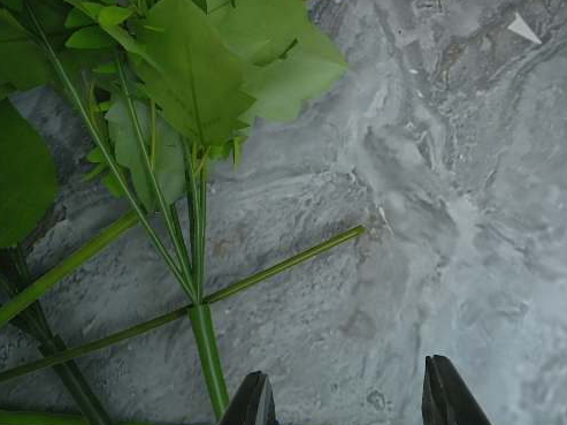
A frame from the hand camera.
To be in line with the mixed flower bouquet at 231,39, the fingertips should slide 0.05 m left.
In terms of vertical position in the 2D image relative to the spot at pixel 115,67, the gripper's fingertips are further down.
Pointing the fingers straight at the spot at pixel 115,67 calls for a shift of 0.09 m left and 0.02 m up.
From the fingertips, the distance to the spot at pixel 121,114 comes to 0.15 m.
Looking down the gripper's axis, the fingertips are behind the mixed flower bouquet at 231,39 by 0.15 m.
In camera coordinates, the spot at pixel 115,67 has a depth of 0.19 m.
